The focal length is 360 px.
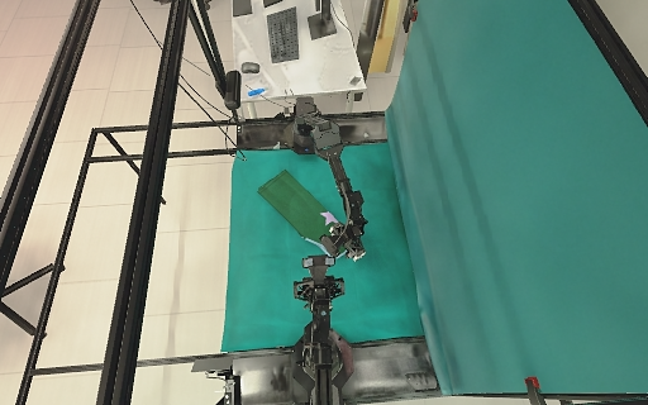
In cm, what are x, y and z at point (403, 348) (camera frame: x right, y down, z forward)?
(27.7, 51.3, 126.4)

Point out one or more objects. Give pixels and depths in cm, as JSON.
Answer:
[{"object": "keyboard", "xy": [289, 39], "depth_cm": 200.0}]

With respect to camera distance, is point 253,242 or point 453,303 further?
point 253,242

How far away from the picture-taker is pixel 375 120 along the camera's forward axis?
1.74 metres

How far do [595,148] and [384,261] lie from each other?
94.8cm

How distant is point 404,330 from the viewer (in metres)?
1.29

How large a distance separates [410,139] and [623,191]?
37.31 inches

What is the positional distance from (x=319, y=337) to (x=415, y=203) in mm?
702

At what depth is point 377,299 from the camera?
4.397 ft

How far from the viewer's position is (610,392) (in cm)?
54.0

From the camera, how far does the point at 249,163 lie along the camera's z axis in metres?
1.61

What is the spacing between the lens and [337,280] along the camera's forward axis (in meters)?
1.06

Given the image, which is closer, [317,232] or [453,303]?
[453,303]

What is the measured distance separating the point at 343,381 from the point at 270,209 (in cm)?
70.9

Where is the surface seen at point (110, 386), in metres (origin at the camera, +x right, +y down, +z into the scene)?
(-0.178, 0.154, 0.301)

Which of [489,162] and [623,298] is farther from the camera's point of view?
[489,162]

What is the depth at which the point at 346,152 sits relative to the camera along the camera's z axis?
5.402 ft

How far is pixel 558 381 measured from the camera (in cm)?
64.0
